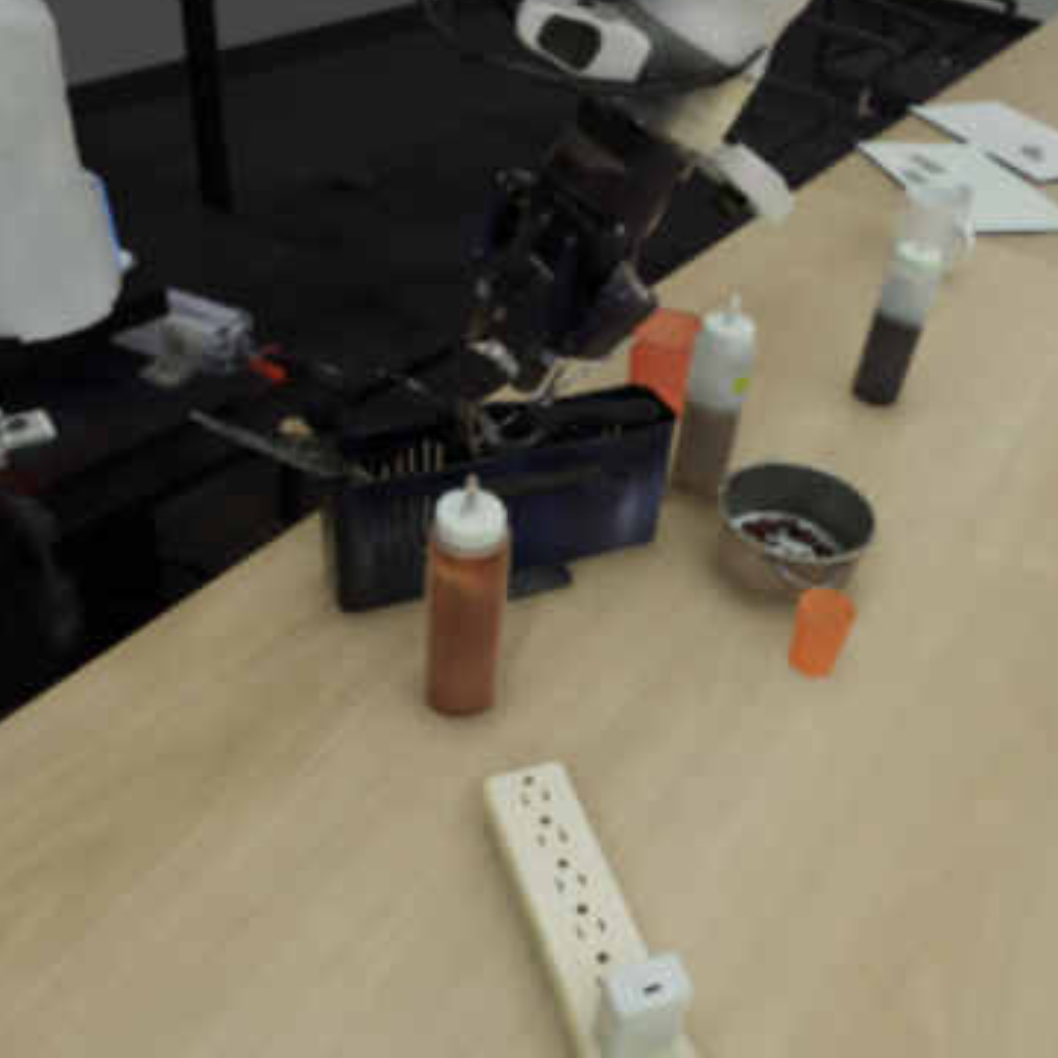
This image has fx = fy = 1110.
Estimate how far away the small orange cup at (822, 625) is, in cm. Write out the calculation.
Physical size: about 6.2 cm
Edges: (810, 676), (832, 589)
Size in the image = sqrt((832 - 810)^2 + (676 - 589)^2) = 90 px
Distance = focal length * physical size / size in the image = 1110 * 6.2 / 90 = 76.5 cm
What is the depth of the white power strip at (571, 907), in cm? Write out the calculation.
Physical size: about 5.3 cm
Edges: (524, 925), (617, 890)
Size in the image = sqrt((617 - 524)^2 + (925 - 890)^2) = 99 px
Distance = focal length * physical size / size in the image = 1110 * 5.3 / 99 = 59.4 cm
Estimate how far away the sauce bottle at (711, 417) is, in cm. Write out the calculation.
Physical size: about 4.7 cm
Edges: (680, 410), (738, 423)
Size in the image = sqrt((738 - 680)^2 + (423 - 410)^2) = 59 px
Distance = focal length * physical size / size in the image = 1110 * 4.7 / 59 = 88.4 cm
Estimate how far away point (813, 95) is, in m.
2.17
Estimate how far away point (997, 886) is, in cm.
66.1
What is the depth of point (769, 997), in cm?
58.9
